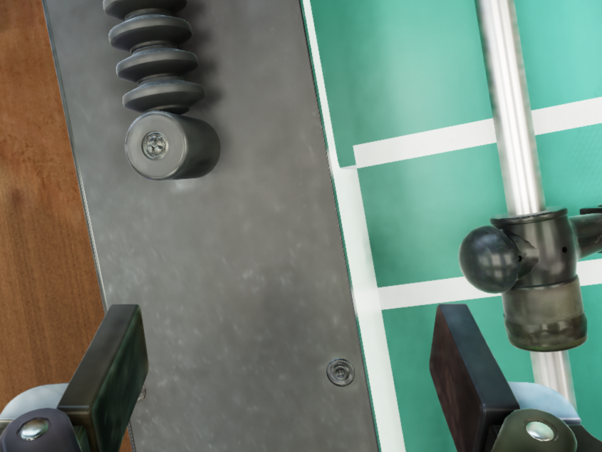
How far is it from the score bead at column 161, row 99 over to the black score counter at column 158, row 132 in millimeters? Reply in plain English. Around 12mm.
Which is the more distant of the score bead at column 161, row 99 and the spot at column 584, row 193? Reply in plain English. The farther one is the spot at column 584, row 193.
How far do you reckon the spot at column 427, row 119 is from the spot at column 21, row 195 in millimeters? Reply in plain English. Around 1180mm, point to point.
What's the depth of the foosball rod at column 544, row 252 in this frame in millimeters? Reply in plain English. Approximately 226mm.
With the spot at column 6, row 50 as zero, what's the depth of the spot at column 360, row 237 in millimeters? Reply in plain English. Just about -924mm.
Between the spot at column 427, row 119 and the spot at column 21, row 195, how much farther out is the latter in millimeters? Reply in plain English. That's about 928mm.
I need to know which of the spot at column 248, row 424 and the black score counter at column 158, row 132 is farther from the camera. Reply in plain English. That would be the spot at column 248, row 424.
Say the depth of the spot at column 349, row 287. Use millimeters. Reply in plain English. Roughly 222mm.
